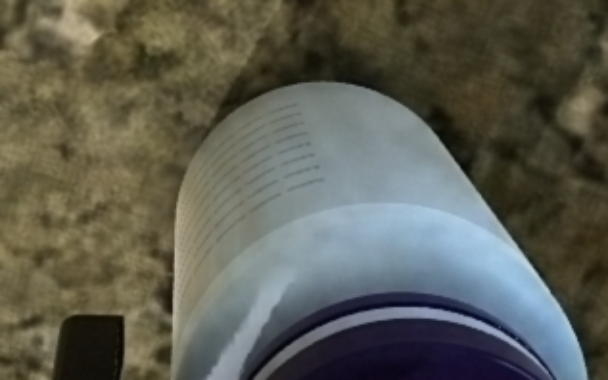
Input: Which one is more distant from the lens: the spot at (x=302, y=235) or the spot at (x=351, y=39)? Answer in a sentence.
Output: Between the spot at (x=302, y=235) and the spot at (x=351, y=39), the more distant from the lens is the spot at (x=351, y=39).
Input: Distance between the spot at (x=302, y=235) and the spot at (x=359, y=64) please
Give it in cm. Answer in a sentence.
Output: A straight line from the spot at (x=302, y=235) to the spot at (x=359, y=64) would be 8.0 cm long.
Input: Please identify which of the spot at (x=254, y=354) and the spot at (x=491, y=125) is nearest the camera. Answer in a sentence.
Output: Of the spot at (x=254, y=354) and the spot at (x=491, y=125), the one in front from the camera's view is the spot at (x=254, y=354).
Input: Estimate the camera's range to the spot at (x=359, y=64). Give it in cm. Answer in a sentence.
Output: The spot at (x=359, y=64) appears at a camera distance of 22.6 cm.
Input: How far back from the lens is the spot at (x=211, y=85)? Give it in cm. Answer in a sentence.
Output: In this image, the depth of the spot at (x=211, y=85) is roughly 22.5 cm.
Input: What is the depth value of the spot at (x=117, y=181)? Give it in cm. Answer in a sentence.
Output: Relative to the camera, the spot at (x=117, y=181) sits at a depth of 22.9 cm.
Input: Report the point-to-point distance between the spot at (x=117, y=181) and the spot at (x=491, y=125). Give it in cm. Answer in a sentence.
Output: A string stretched from the spot at (x=117, y=181) to the spot at (x=491, y=125) would measure 6.6 cm.
